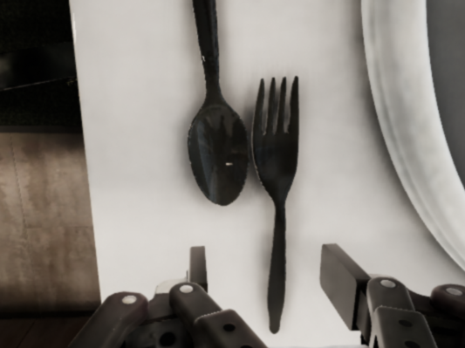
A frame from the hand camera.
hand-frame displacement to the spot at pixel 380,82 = right 6 cm; up 8 cm; forward 2 cm
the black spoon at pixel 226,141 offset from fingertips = left 1 cm; up 5 cm; forward 3 cm
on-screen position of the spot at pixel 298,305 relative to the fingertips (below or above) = below
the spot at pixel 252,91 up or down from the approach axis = up
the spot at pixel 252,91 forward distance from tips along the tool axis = 3 cm
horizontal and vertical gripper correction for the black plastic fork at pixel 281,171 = right 1 cm; up 4 cm
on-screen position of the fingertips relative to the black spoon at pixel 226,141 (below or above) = below
